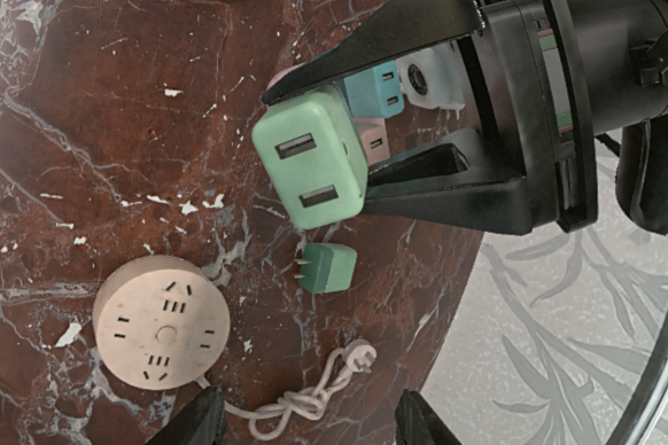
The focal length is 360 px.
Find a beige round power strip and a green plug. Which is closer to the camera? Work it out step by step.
Beige round power strip: pixel (164, 312), depth ≈ 22.1 cm
Green plug: pixel (326, 268), depth ≈ 30.5 cm
Compare the depths: 22.1 < 30.5
Answer: beige round power strip
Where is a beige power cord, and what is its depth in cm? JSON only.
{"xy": [360, 351], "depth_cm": 36.8}
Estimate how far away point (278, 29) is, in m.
0.257
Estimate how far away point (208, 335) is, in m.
0.245
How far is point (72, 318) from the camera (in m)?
0.207
